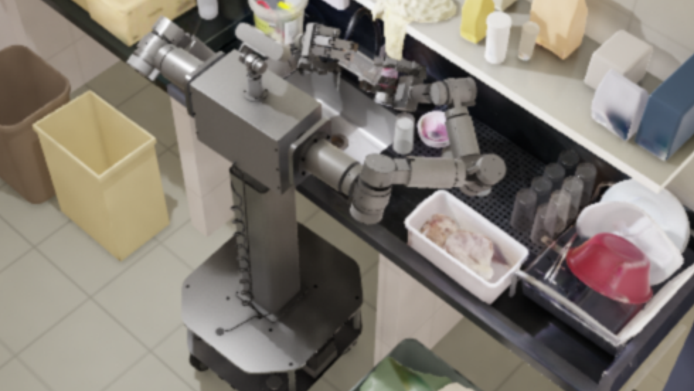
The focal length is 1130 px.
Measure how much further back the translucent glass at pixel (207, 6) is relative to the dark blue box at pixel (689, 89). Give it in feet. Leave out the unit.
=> 3.6
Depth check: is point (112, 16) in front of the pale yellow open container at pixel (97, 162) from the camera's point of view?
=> yes
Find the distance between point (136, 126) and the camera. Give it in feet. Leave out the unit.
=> 13.2
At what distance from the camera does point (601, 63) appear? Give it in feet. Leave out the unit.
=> 9.2
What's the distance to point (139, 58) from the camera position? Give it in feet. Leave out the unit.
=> 10.3
